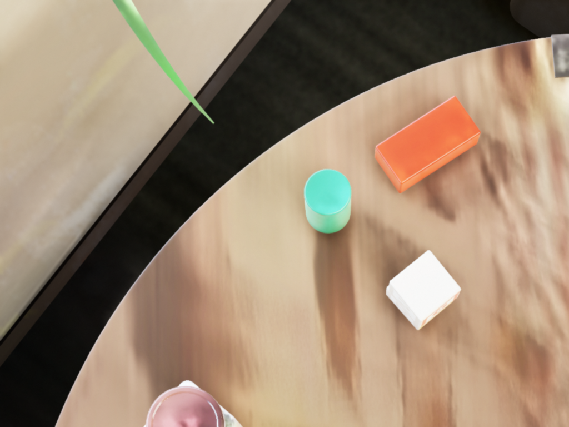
Query: The spot at pixel [80, 252]: less than 5000 mm from camera?
Result: yes
Query: The white block at [422, 281]: less than 600 mm from camera?
Result: no
Query: The green cylinder at [322, 189]: less than 470 mm from camera?
Result: no
